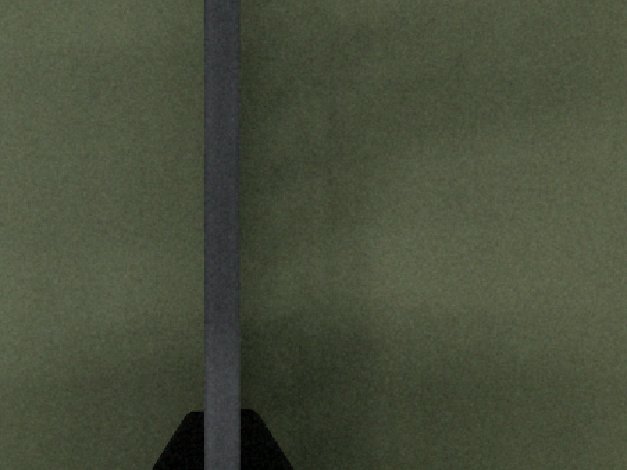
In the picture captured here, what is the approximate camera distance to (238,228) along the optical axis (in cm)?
7.7

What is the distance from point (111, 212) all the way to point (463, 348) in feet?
0.289

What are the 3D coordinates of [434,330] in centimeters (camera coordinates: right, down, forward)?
(2.8, 2.2, 18.0)

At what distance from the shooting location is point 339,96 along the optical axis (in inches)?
6.91

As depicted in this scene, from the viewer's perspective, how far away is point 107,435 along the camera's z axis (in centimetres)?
17.2

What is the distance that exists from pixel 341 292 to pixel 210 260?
10.3 centimetres

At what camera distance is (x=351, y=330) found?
178 millimetres

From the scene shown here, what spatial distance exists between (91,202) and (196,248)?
27 millimetres

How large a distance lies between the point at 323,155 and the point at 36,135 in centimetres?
6.7

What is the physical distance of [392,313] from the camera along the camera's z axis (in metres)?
0.179

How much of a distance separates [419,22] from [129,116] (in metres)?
0.071

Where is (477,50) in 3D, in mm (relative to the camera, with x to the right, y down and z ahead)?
(38, -43, 179)

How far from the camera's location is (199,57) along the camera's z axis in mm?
171

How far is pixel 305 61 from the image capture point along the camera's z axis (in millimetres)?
174

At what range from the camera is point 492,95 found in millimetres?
180

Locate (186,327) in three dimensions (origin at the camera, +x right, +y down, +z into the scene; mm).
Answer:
(-30, 22, 173)

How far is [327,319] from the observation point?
0.177 meters
